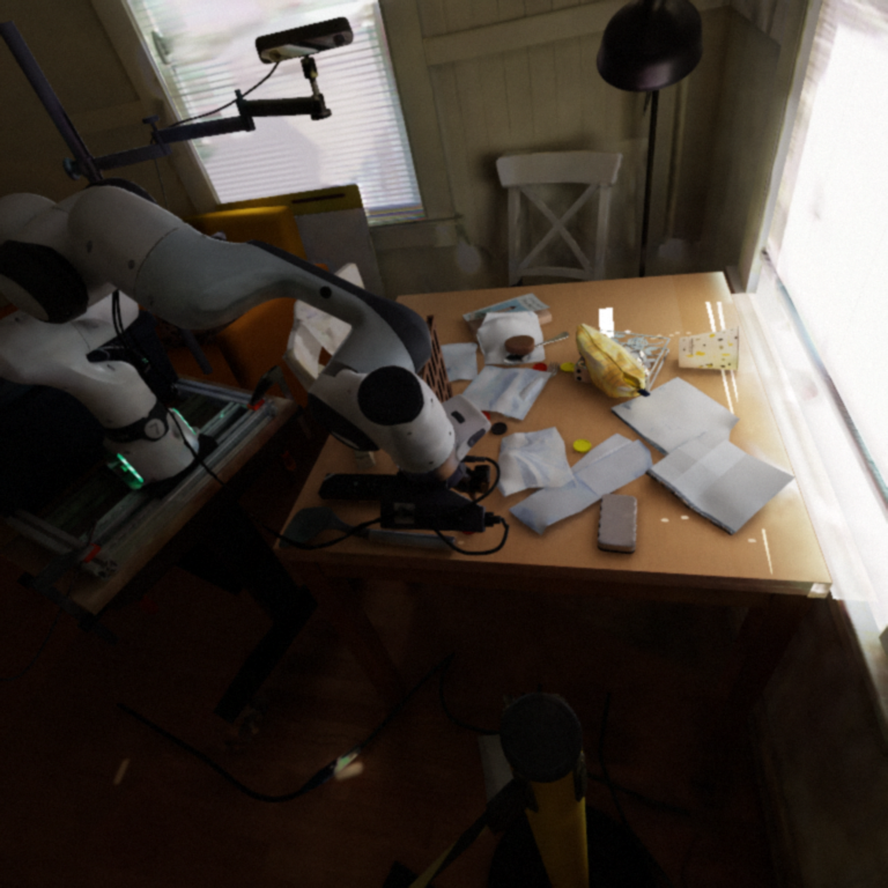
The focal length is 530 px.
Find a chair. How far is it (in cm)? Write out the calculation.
Position in the image: (519, 174)
Opposite edges: (507, 221), (610, 213)
Apparent span = sqrt((610 - 507)^2 + (221 - 213)^2) = 103 px
Real span ≈ 36.6 cm
Depth = focal length * real span / apparent span = 530 * 36.6 / 103 = 188.3 cm
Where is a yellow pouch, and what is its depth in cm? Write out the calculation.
Position in the image: (609, 362)
Opposite edges: (590, 382), (624, 349)
Apparent span = sqrt((624 - 590)^2 + (382 - 349)^2) = 47 px
Real span ≈ 9.3 cm
Depth = focal length * real span / apparent span = 530 * 9.3 / 47 = 104.9 cm
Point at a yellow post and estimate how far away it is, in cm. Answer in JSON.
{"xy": [569, 851], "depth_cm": 58.1}
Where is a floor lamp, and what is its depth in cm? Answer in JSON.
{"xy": [627, 52], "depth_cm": 102.6}
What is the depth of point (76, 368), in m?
0.92
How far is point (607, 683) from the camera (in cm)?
140.4
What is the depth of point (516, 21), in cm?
160.1
